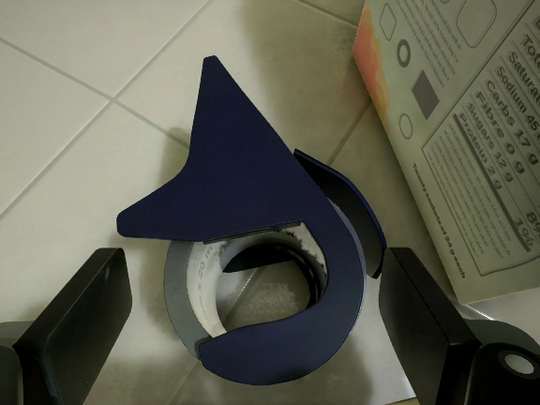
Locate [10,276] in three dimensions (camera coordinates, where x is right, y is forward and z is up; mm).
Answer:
(-105, 145, -30)

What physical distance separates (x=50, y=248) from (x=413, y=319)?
0.465ft

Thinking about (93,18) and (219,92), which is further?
(93,18)

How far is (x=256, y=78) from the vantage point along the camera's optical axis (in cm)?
18.0

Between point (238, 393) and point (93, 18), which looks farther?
point (93, 18)

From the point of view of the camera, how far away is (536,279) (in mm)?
98

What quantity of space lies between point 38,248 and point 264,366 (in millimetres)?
119

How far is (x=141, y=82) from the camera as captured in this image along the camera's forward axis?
180mm

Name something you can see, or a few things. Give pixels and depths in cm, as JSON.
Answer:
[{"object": "blue tape dispenser", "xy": [245, 209], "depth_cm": 9.4}]

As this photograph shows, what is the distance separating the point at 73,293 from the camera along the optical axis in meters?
0.08

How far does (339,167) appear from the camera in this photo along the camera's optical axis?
16.2cm

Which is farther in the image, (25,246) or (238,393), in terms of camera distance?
(25,246)

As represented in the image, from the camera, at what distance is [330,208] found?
0.308 feet

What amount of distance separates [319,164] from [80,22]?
0.17 meters

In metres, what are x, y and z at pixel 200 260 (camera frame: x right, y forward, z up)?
(-0.021, 0.106, -0.017)

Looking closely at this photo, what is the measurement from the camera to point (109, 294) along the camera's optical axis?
91mm

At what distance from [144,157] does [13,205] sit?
6.0cm

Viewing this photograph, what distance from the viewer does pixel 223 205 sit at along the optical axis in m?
0.09
